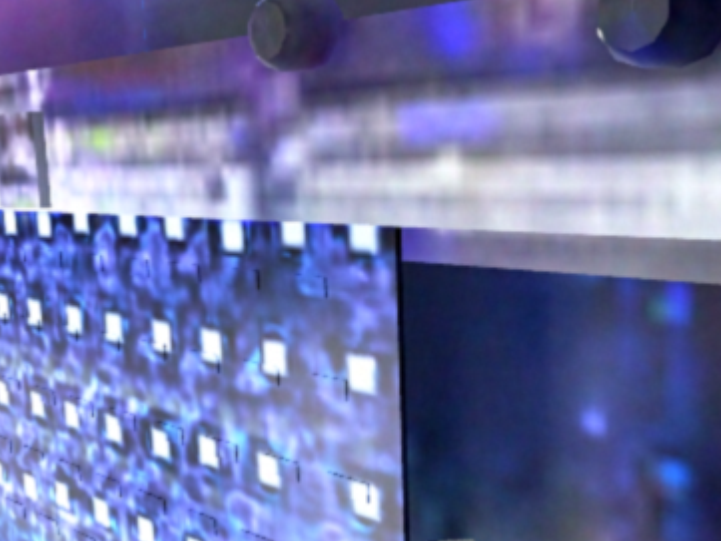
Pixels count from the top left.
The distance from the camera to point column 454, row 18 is 17 cm.
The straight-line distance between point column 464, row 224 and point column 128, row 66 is 10 cm.
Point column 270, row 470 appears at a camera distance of 22 cm.
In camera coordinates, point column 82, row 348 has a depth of 27 cm.
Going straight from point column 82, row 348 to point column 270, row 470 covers 8 cm.
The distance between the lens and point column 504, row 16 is 17 cm.
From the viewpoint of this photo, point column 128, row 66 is 24 cm away.
